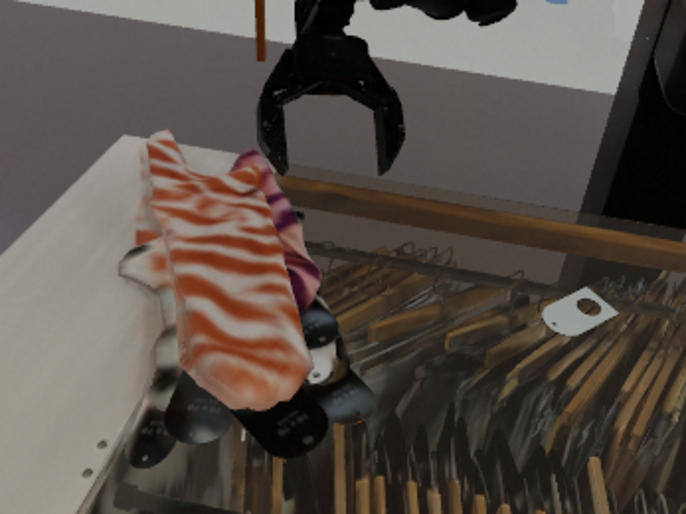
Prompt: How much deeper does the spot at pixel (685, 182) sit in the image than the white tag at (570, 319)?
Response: 0.305 meters.

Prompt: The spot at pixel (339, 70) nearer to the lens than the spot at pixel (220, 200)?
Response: Yep.

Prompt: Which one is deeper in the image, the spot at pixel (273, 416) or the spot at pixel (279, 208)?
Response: The spot at pixel (279, 208).

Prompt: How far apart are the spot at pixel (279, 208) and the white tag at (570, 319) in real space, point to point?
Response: 0.375 meters.

